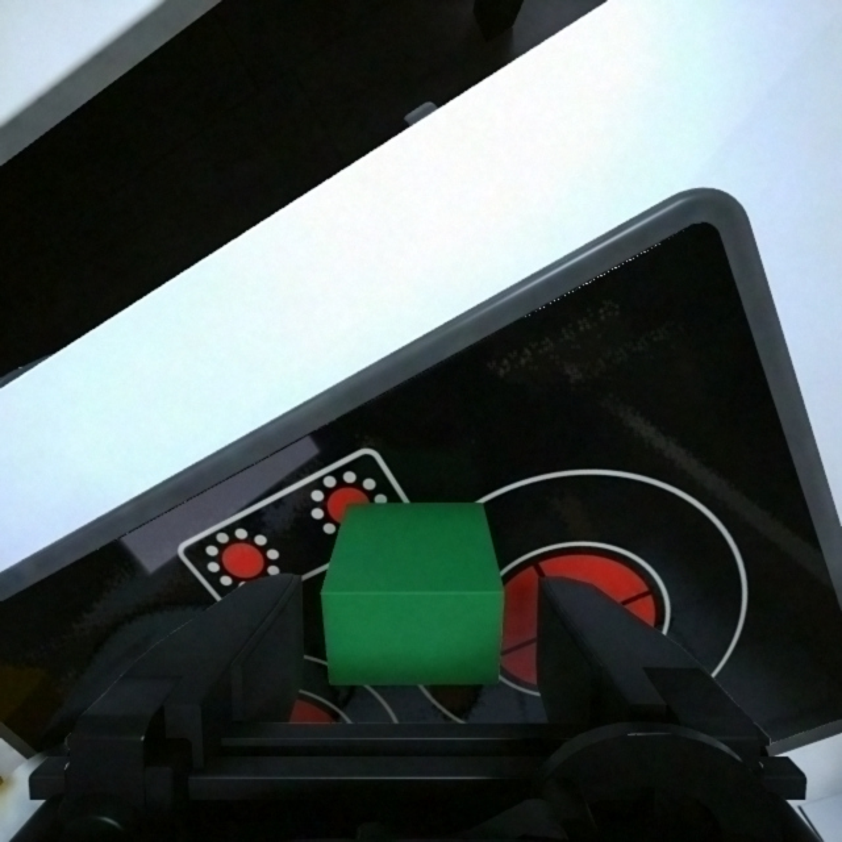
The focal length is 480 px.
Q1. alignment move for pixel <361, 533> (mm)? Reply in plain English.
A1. 15 millimeters left and 16 millimeters up in the gripper frame.

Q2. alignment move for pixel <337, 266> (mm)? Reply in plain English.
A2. 20 millimeters left and 81 millimeters up in the gripper frame.

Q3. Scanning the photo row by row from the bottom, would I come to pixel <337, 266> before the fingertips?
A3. No.

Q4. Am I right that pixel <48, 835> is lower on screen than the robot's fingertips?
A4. Yes.

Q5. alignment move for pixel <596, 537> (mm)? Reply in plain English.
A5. 51 millimeters right and 9 millimeters up in the gripper frame.

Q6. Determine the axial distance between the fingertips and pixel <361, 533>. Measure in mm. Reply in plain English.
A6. 13 millimeters in the pointing direction.

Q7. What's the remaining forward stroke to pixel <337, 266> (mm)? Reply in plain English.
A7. 16 millimeters ahead.

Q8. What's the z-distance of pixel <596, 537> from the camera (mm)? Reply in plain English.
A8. 138 millimeters.

